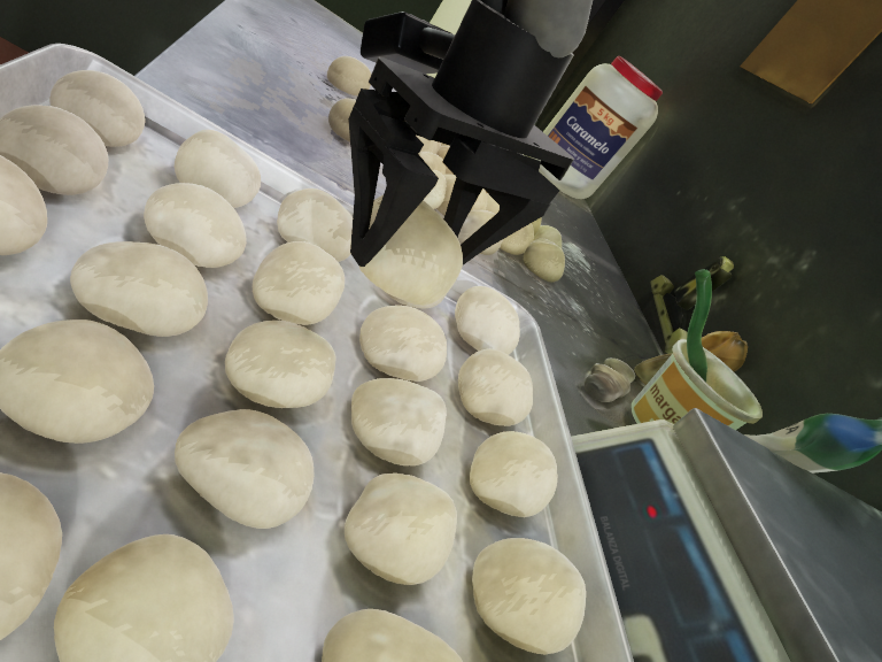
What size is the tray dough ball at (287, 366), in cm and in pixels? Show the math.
Actual size ≈ 6.2 cm
Edge pixels: (229, 347), (331, 381)
Size in the image = √((331 - 229)² + (381 - 347)²) = 108 px
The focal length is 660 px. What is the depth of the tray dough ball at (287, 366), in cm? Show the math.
Distance = focal length · actual size / size in the image = 660 · 6.2 / 108 = 37.9 cm
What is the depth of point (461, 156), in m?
0.33
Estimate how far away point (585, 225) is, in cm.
124.5
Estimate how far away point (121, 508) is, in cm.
28.5
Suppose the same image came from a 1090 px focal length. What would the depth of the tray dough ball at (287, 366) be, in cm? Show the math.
Distance = focal length · actual size / size in the image = 1090 · 6.2 / 108 = 62.6 cm
